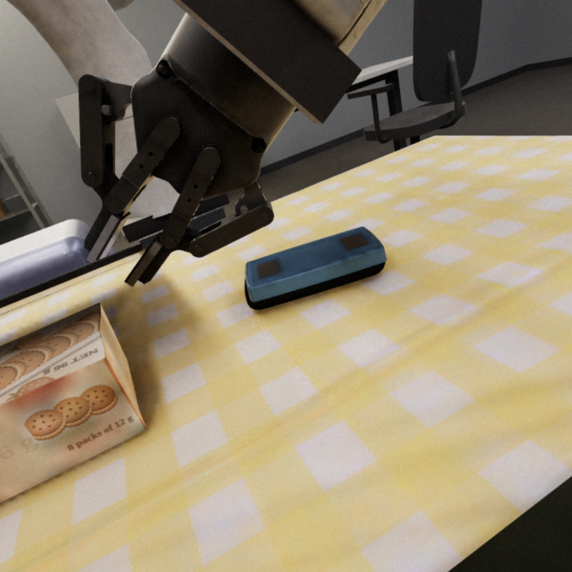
Does the camera see the blue eraser at (x=320, y=259) at a greater distance than the surface at (x=246, y=31)?
Answer: Yep
what's the real distance the biscuit box at (x=26, y=401) to the surface at (x=269, y=290)
In cm, please. Just the number.
Answer: 16.6
Tell me how much more distant the surface at (x=269, y=290) is than the biscuit box at (x=26, y=401). In cm, please. Just the number.
Answer: 10.4
What is the depth value of the surface at (x=4, y=324), in cm? Just the number.
Answer: 44.2
Estimate the camera's range to the surface at (x=202, y=63). In cm, please. Just the number.
Answer: 19.7
depth from camera for the surface at (x=259, y=391)
In cm, please. Just the number.
Answer: 22.9
Please report the distance between the lens and the surface at (x=261, y=379). In cm, please. Just the number.
Answer: 23.7
